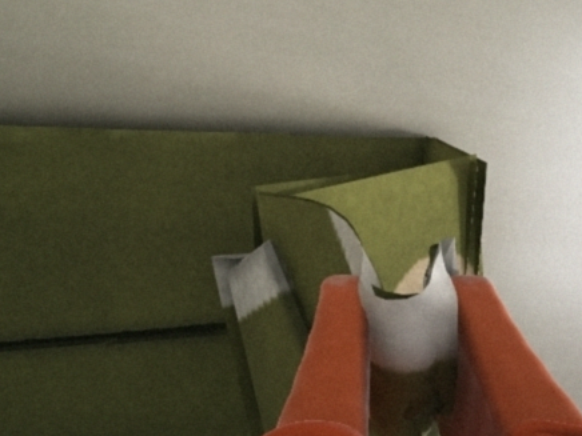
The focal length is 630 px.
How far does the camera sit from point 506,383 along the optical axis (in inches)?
2.90

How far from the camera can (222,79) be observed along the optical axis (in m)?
0.255

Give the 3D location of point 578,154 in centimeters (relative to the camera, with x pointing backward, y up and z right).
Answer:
(-32.4, 3.4, 15.3)

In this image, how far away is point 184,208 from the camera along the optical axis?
25.4cm

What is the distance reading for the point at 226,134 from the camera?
0.832ft

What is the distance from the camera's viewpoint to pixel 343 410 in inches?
2.76

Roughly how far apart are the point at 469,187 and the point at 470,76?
98 millimetres

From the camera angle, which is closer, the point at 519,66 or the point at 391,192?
the point at 391,192

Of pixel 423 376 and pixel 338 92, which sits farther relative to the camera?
pixel 338 92

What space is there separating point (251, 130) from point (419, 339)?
0.621 feet

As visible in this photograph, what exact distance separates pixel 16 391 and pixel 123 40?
0.461 ft

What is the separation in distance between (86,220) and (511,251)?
8.31 inches

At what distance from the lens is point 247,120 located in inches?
10.34

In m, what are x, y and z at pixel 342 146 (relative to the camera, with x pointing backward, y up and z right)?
(-0.270, 0.031, 0.022)

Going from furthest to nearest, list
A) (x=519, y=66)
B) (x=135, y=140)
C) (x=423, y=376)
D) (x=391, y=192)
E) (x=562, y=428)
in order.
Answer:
(x=519, y=66) > (x=135, y=140) > (x=391, y=192) > (x=423, y=376) > (x=562, y=428)

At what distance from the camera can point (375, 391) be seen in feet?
0.314

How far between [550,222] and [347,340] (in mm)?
280

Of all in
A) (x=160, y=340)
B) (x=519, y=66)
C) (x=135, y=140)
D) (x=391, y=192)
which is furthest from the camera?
(x=519, y=66)

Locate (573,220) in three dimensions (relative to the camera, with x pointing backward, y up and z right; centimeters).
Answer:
(-33.4, -0.2, 15.4)

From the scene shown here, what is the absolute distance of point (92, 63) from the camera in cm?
23.8

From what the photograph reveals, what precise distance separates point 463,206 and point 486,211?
106mm

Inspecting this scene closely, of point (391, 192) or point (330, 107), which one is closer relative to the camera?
point (391, 192)

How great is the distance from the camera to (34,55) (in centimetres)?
23.2
